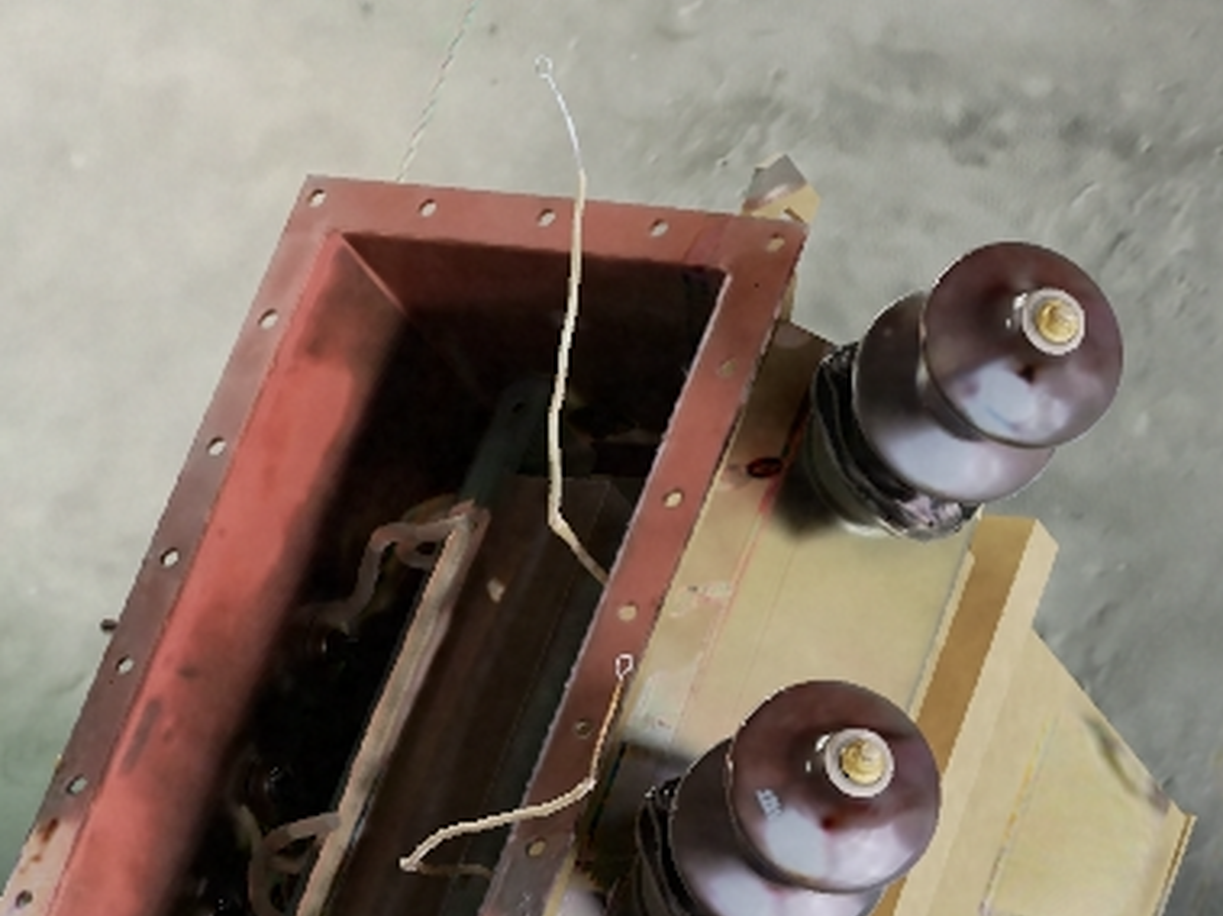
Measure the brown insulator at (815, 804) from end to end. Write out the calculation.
Physical size: about 17.5 cm
Edges: (706, 914), (906, 714)
Size in the image = sqrt((906 - 706)^2 + (914 - 714)^2) = 283 px
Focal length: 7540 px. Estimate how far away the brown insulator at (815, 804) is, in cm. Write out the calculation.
Distance from the camera = focal length * physical size / size in the image = 7540 * 17.5 / 283 = 466.3 cm
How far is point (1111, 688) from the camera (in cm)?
551.2
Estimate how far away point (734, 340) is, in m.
4.75
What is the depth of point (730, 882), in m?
4.54
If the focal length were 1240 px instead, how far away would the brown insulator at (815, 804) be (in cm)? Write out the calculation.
Distance from the camera = focal length * physical size / size in the image = 1240 * 17.5 / 283 = 76.7 cm
